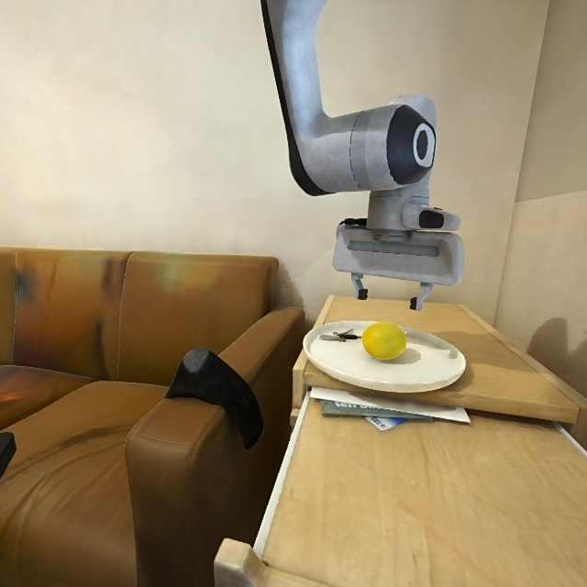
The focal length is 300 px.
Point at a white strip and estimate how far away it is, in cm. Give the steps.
Position in the image: (364, 399)
Edges: (311, 390), (467, 415)
Size in pixels = sqrt((467 - 311)**2 + (415 - 390)**2) = 158 px
Actual size ~ 21.9 cm
Distance = focal length * actual size / size in pixels = 300 * 21.9 / 158 = 41.6 cm
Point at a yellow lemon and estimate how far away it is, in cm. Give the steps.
Position in the image: (391, 346)
Edges: (362, 340), (407, 340)
Size in pixels = 407 - 362 = 45 px
Actual size ~ 7.1 cm
Distance = focal length * actual size / size in pixels = 300 * 7.1 / 45 = 47.3 cm
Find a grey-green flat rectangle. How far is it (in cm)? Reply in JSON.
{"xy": [343, 409], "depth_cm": 42.3}
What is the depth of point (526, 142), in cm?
78.8
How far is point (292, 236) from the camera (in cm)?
100.6
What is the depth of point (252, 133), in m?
0.97
